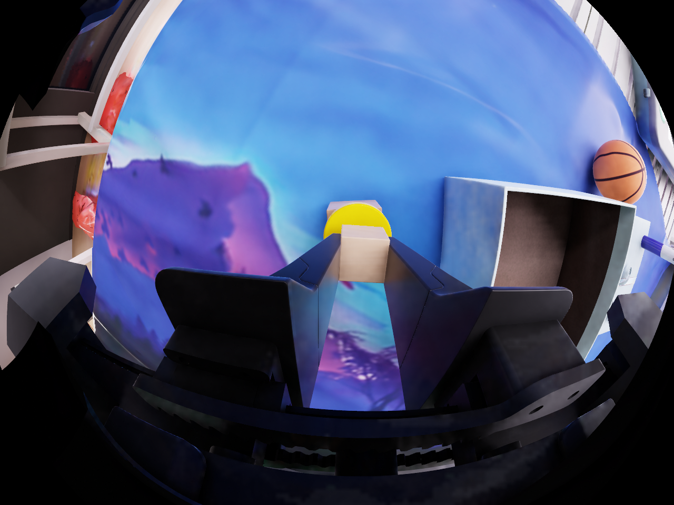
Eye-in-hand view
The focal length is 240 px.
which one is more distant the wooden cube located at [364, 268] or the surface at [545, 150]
The surface at [545, 150]
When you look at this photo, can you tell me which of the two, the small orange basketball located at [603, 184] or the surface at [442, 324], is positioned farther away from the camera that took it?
The small orange basketball located at [603, 184]
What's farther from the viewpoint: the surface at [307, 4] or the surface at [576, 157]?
The surface at [576, 157]
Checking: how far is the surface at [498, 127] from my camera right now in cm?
Roughly 13.4cm
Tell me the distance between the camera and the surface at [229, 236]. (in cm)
Roughly 17.0cm
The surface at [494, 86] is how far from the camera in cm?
Roughly 12.3cm
